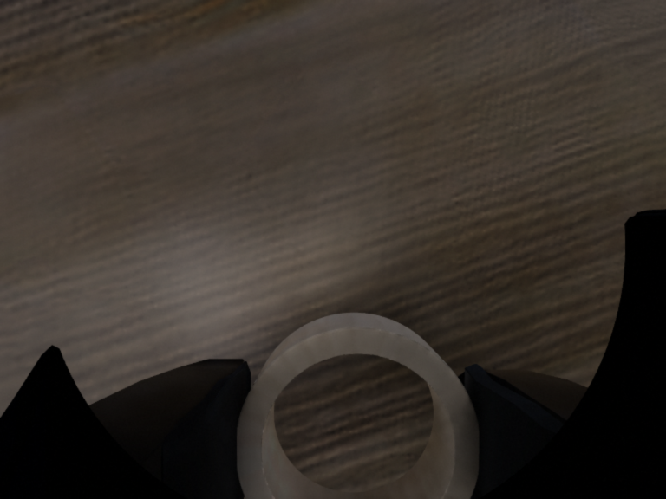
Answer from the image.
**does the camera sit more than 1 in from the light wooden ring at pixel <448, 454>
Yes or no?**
Yes

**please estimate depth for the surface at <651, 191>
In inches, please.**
About 4.5 in

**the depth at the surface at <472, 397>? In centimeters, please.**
About 6.7 cm

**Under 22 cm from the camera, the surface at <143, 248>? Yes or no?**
Yes

